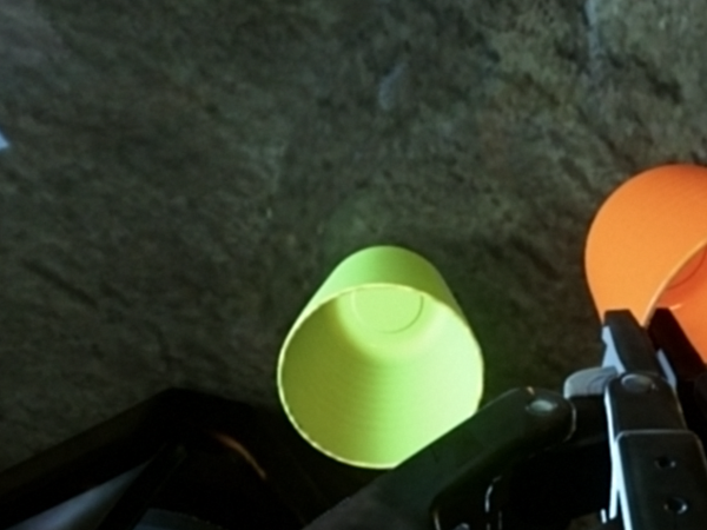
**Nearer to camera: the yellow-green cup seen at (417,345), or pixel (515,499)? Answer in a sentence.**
In the depth comparison of the yellow-green cup seen at (417,345) and pixel (515,499), the closer one is pixel (515,499).

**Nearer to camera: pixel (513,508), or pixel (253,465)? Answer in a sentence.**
In the depth comparison of pixel (513,508) and pixel (253,465), the closer one is pixel (513,508).

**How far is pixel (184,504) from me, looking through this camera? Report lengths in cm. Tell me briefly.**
In camera coordinates, pixel (184,504) has a depth of 33 cm.

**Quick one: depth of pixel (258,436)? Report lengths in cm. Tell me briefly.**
From the lens, pixel (258,436) is about 35 cm away.

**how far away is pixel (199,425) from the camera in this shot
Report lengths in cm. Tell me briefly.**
The photo places pixel (199,425) at a depth of 33 cm.

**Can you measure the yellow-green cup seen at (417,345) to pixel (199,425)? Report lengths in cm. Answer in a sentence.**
Measured in 3D, the distance from the yellow-green cup seen at (417,345) to pixel (199,425) is 10 cm.

